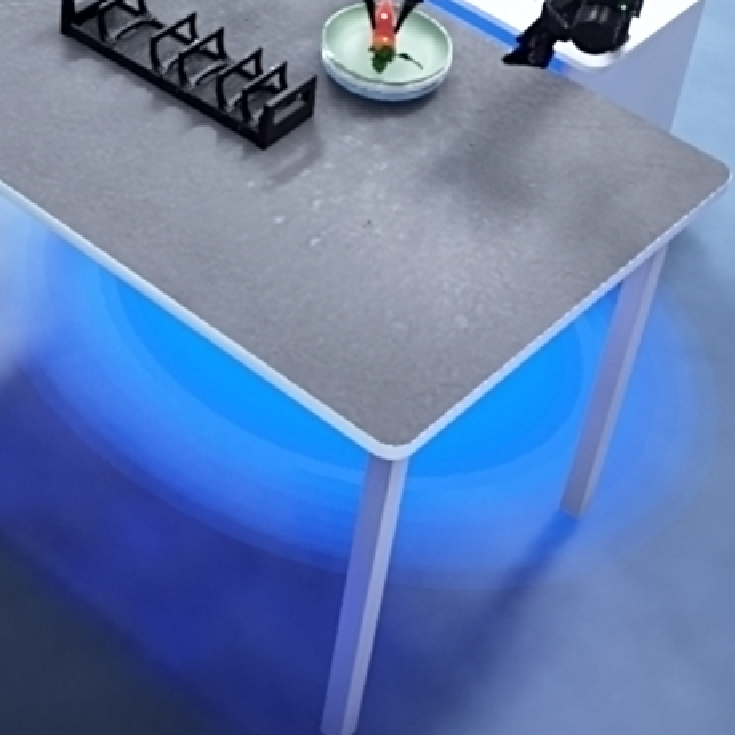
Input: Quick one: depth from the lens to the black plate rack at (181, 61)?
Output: ~2.79 meters
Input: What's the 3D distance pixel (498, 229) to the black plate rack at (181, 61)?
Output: ~0.53 meters
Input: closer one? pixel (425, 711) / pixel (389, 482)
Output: Pixel (389, 482)
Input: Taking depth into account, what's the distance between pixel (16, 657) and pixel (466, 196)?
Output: ~1.02 meters
